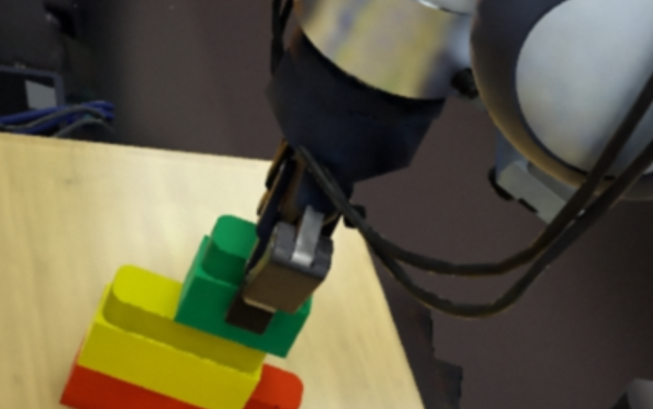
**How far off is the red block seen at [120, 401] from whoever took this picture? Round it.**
About 74cm from the camera.

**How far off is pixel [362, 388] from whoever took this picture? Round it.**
About 85cm from the camera.

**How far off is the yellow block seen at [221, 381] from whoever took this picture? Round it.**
About 72cm from the camera.

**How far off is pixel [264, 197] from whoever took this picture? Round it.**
About 68cm from the camera.

